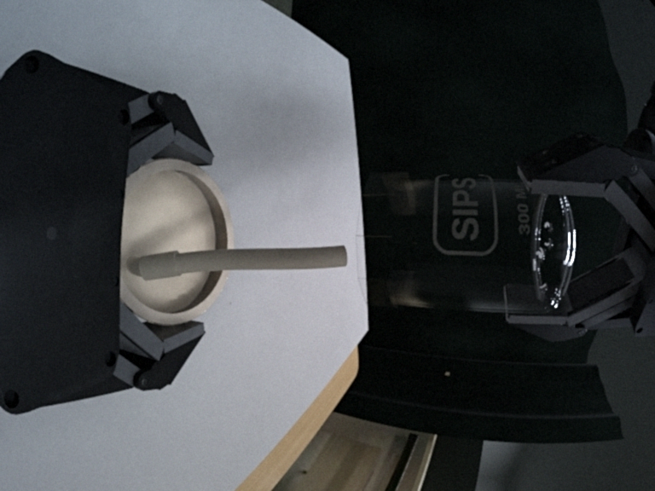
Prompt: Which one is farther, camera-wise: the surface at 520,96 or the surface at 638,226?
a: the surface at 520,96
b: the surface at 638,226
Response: a

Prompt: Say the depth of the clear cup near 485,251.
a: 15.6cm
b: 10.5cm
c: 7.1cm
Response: b

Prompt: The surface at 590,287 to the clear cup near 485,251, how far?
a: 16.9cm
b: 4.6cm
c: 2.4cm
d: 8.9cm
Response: d

